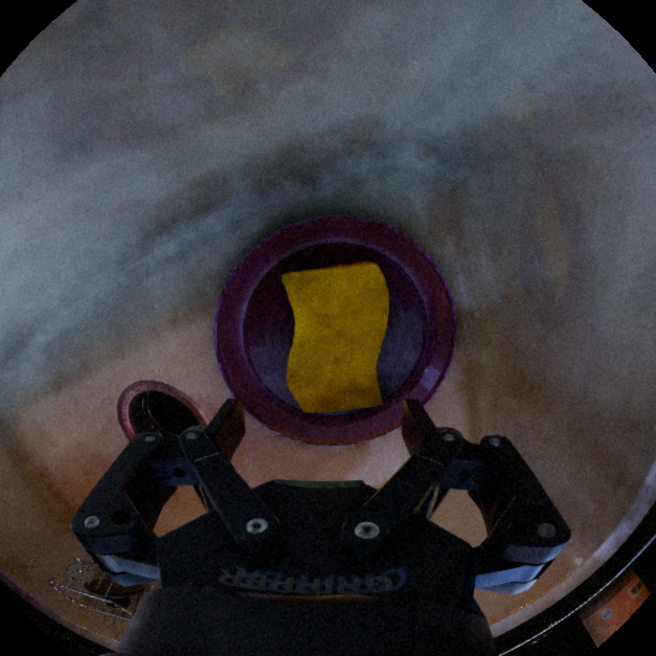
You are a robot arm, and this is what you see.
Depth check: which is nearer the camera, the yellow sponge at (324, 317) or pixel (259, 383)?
yellow sponge at (324, 317)
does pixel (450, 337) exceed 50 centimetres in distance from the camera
no
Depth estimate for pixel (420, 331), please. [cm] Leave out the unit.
22.9
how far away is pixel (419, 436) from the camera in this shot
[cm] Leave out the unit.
11.5
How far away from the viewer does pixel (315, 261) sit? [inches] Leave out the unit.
8.2
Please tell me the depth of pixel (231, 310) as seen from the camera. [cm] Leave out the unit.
20.7
